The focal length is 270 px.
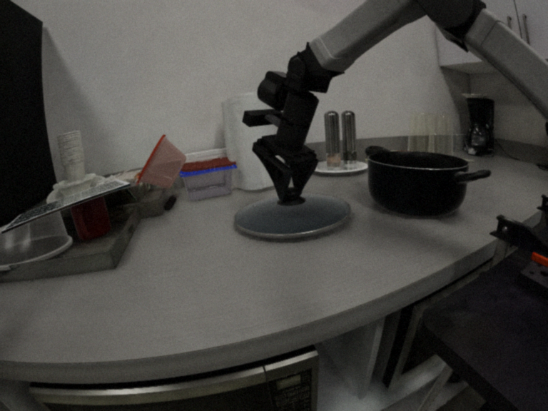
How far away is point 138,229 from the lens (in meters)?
0.57

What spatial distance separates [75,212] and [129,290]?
0.29 m

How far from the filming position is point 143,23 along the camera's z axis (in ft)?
2.41

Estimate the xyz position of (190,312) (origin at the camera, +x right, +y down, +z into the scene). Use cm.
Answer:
(-10.1, 12.8, 29.4)

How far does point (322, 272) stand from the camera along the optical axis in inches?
13.98

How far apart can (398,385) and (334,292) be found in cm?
45.9

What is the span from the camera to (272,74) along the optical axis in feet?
1.52

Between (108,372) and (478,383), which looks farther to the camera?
(108,372)

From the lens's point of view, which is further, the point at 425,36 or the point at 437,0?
the point at 425,36

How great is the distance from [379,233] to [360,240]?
0.143ft

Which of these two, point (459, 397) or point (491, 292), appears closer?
point (491, 292)

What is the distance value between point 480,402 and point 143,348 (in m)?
1.35

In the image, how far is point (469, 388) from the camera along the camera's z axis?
78.7cm

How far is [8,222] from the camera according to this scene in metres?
0.48

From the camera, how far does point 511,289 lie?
0.623 ft

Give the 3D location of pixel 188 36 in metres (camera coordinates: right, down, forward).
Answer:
(-0.309, -0.611, 0.802)

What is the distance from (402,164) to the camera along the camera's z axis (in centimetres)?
66.8
